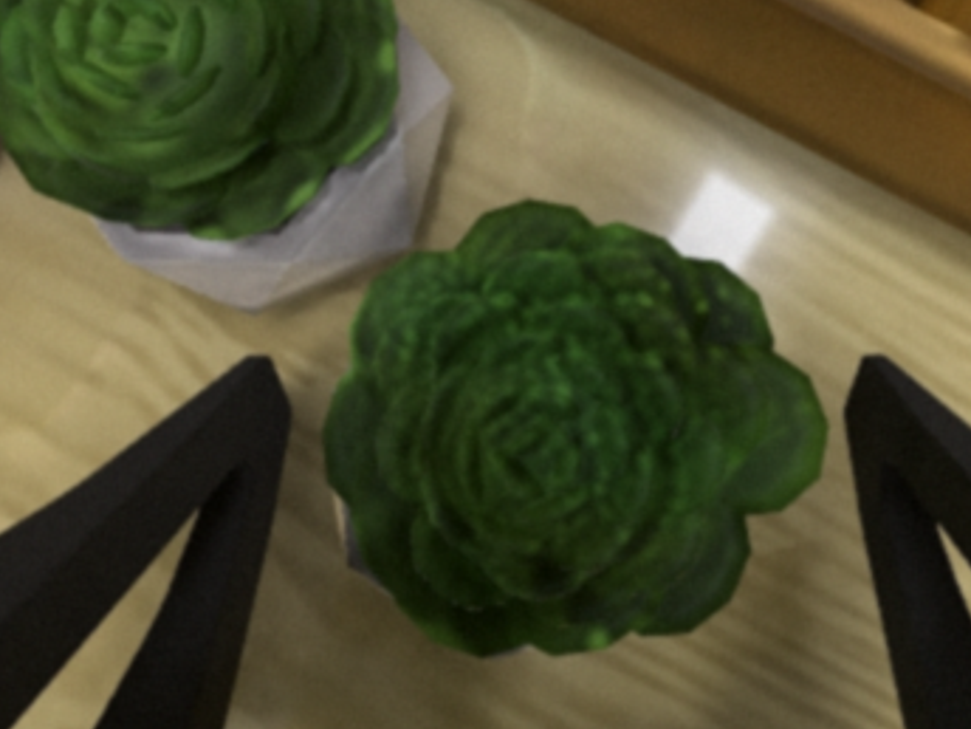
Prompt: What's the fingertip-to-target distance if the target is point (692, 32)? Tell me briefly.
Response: Point (692, 32) sits 6.4 cm from the gripper's fingertips.

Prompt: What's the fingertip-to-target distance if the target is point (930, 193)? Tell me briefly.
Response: Point (930, 193) sits 7.9 cm from the gripper's fingertips.

